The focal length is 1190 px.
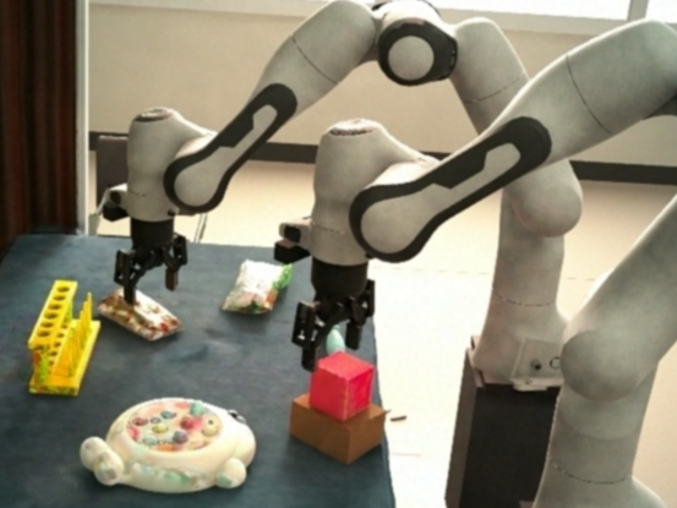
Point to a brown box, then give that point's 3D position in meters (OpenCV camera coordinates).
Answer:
[359, 440], at (0.031, 0.279, 1.783)

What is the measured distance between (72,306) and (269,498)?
66.7 cm

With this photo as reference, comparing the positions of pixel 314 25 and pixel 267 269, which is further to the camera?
pixel 267 269

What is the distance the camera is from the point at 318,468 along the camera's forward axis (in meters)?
1.765

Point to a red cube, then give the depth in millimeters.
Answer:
(343, 376), 1754 millimeters

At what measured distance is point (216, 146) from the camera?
183.8 centimetres

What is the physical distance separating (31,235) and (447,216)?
130.0cm

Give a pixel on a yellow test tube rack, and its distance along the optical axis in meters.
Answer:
[54, 353], 1.981 meters

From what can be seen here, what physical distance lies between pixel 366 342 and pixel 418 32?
0.619 metres

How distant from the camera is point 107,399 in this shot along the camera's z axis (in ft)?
6.187

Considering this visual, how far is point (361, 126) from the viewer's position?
4.934 ft

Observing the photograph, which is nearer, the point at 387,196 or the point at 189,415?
the point at 387,196

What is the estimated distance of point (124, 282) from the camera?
199.6cm

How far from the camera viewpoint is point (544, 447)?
2.084m

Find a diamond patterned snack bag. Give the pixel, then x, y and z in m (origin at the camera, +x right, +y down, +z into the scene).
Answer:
(134,318), at (-0.358, 0.114, 2.071)

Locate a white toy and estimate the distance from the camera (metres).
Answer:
[214,441], 1.719 metres

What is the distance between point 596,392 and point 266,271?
0.985m

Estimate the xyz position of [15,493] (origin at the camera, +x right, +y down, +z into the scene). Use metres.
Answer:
(-0.451, 0.335, 1.642)

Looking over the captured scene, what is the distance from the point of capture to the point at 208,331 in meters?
2.123

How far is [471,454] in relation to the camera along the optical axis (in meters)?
2.086

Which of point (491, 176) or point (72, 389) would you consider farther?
point (72, 389)

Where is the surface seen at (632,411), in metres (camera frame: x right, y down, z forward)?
(0.371, 0.199, 1.516)
